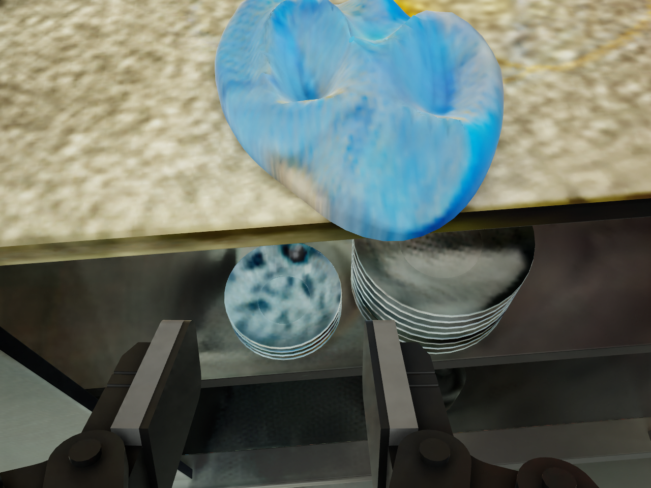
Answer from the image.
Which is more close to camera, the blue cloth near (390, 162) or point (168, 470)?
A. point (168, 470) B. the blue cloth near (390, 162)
A. point (168, 470)
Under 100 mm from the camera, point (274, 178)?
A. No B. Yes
A. No
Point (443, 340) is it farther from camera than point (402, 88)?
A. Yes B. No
A. Yes
